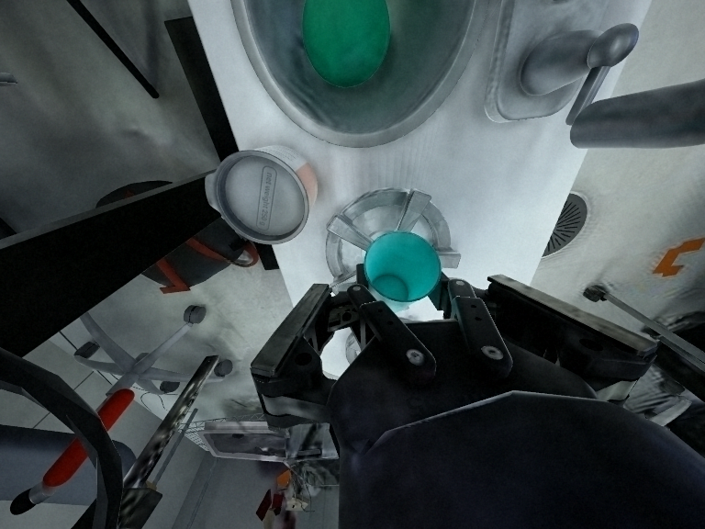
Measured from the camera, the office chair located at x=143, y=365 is 83.3 cm away.
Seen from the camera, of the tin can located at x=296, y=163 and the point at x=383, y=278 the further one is the point at x=383, y=278.
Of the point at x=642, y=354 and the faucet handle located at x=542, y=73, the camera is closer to the point at x=642, y=354.
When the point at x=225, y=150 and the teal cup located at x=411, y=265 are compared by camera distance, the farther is the point at x=225, y=150.
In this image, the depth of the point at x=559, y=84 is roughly 13.2 cm.
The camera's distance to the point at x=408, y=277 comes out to 18.7 cm.
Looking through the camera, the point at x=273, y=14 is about 15.9 cm away.
